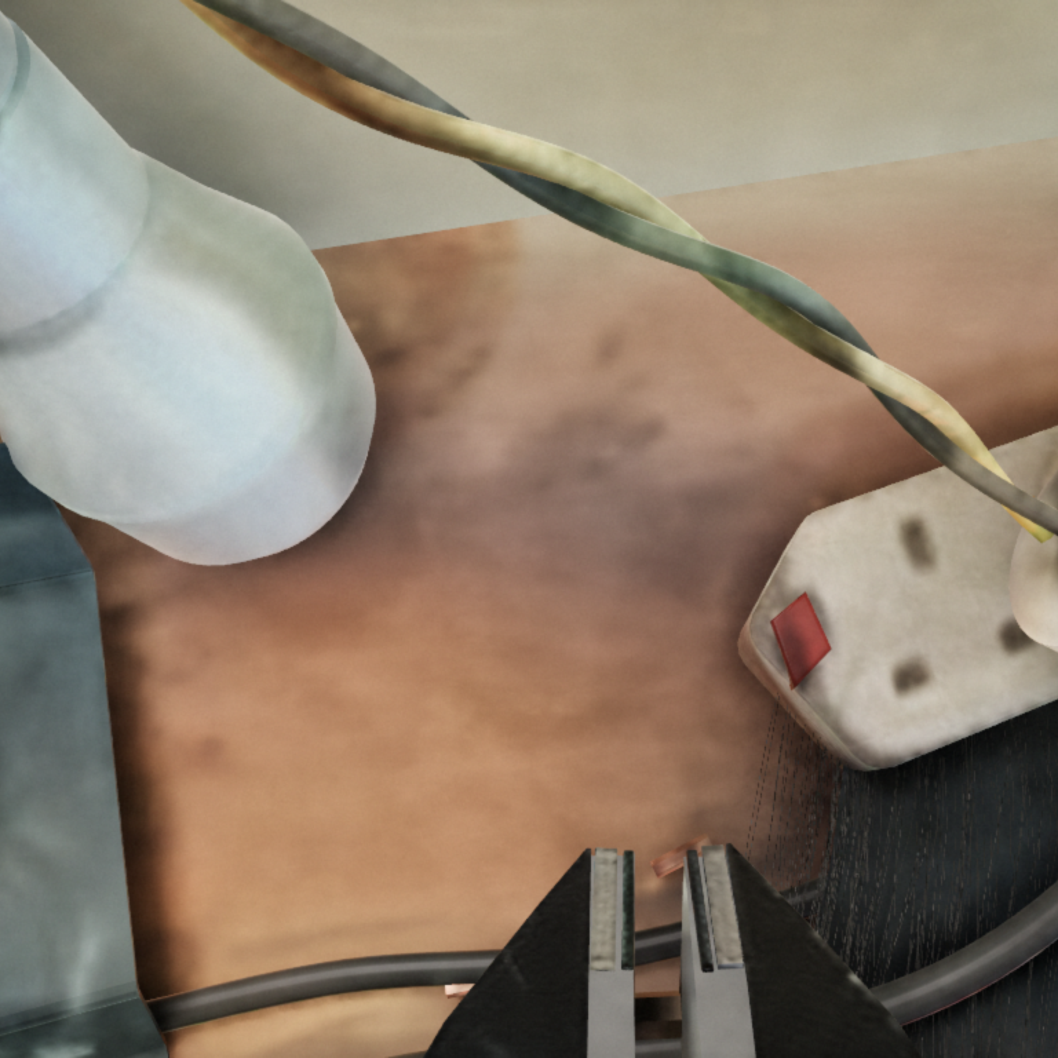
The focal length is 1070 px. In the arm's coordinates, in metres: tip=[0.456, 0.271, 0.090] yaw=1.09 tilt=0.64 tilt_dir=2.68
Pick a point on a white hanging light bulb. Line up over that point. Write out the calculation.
White hanging light bulb: pixel (252, 433)
Where the gripper would land: (648, 903)
Offset right in the picture ≈ -0.064 m
Offset up in the picture ≈ 0.076 m
Picture right, in the arm's axes = (cos(yaw), sin(yaw)) = (cos(1.09), sin(1.09)) = (0.462, 0.887)
Picture up, in the arm's axes = (-sin(yaw), cos(yaw)) = (-0.887, 0.462)
Move = offset right × picture right + offset up × picture up = -0.064 × (0.462, 0.887) + 0.076 × (-0.887, 0.462) = (-0.097, -0.022) m
Goal = tip + move = (0.456, 0.271) + (-0.097, -0.022) = (0.359, 0.249) m
Distance to move = √((-0.097)² + (-0.022)²) = 0.099 m
Lined up to begin with (within 0.02 m)? 0.099 ≥ 0.02, so no
